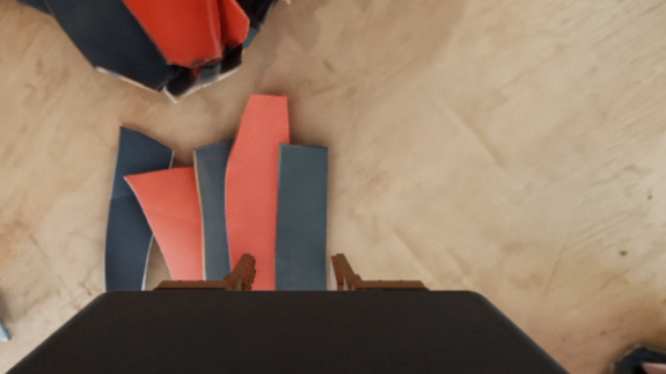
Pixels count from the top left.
- Align with the red tapering strip at column 160, row 191: left or right?
= left
- which direction should the robot hand go, and how much, to face the coral-red strip at column 250, row 213 straight on
[m] A rough figure will do.
= left by 0.02, up by 0.03
- how much do we translate the arm in the plane perpendicular to the gripper's axis to target the dark blue-grey strip at column 292, row 225
[m] A rough figure will do.
= left by 0.00, up by 0.02
- How far do I shift left or right to line up with the spot at pixel column 35, row 307 in m? A rough figure will do.
= left by 0.18
- How far away along the pointing direction is the dark blue-grey strip at column 292, row 225 from the gripper fingertips in m? A rough figure will do. Number only.
= 0.01
